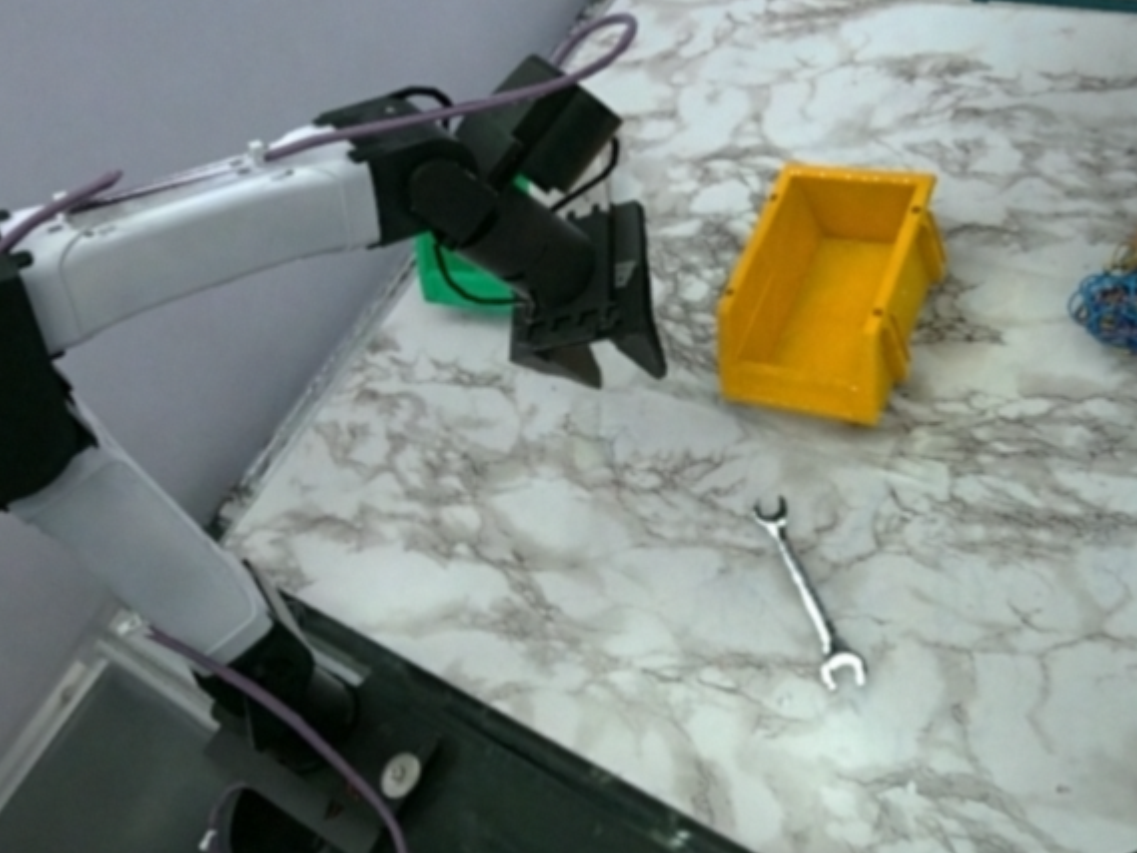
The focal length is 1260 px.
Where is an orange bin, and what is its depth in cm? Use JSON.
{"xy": [850, 274], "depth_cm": 97.5}
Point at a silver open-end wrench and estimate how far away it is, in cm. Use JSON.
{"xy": [792, 558], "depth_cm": 84.4}
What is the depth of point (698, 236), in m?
1.070
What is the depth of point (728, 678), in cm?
81.8
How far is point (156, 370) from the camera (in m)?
1.082
